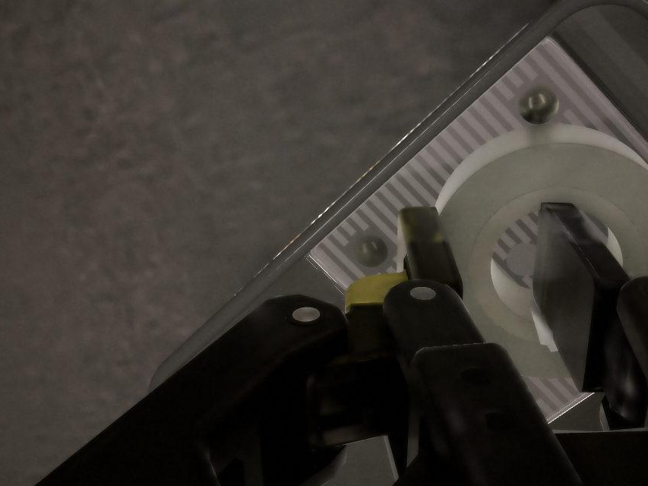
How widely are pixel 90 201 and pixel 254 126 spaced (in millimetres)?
49

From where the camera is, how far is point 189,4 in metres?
0.190

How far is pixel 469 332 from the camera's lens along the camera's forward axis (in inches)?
4.53

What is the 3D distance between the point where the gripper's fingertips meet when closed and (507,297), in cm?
1.7

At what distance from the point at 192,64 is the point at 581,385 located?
0.373 feet

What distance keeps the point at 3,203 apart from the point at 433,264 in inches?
5.02

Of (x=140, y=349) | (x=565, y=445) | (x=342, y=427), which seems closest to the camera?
(x=565, y=445)

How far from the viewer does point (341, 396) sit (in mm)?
122

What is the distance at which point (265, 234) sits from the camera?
0.680ft

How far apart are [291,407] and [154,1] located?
0.112 metres

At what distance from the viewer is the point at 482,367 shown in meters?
0.100

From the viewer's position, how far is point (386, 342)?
0.124 m

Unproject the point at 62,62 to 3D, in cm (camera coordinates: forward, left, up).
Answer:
(19.9, 6.4, 4.4)

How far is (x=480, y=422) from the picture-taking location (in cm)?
9.0

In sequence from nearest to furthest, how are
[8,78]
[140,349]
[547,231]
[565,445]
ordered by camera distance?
[565,445]
[547,231]
[8,78]
[140,349]

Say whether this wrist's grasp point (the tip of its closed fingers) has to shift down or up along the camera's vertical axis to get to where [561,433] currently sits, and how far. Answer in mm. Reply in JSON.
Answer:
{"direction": "down", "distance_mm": 22}

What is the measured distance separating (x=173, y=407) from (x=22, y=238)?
135mm

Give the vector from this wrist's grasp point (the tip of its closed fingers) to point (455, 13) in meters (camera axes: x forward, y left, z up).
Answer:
(0.009, 0.005, 0.052)

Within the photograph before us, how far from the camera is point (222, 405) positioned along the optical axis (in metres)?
0.101

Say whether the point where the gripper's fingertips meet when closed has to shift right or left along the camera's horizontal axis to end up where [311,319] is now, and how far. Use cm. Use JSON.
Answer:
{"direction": "left", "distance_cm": 3.6}

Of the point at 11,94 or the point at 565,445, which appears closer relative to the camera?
the point at 565,445

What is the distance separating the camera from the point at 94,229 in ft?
0.701

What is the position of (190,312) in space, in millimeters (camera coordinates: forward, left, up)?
(218, 36, -19)

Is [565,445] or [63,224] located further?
[63,224]

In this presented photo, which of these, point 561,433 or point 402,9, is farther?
point 402,9

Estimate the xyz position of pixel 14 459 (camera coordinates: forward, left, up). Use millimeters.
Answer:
(245, 93, -65)

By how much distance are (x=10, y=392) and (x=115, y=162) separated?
0.263 feet
